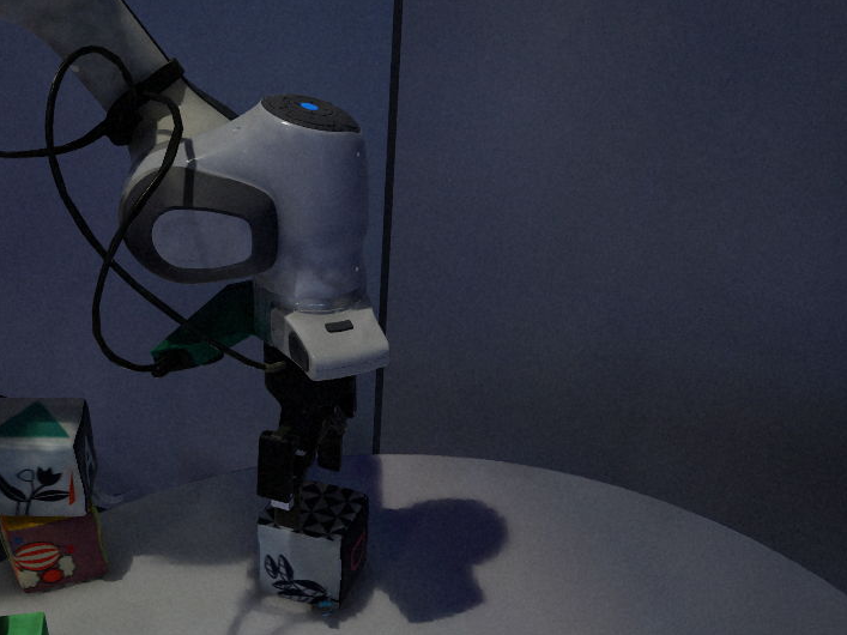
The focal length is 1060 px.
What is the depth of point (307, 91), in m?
1.56
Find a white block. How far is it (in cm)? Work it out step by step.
Location: (48, 457)
Opposite edges: (56, 397), (56, 516)
Size in the image = 516 - 397 = 119 px
Physical size: about 10.4 cm
Depth = focal length * physical size / size in the image = 1060 * 10.4 / 119 = 92.6 cm
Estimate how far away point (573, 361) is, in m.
1.62
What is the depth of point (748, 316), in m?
1.49
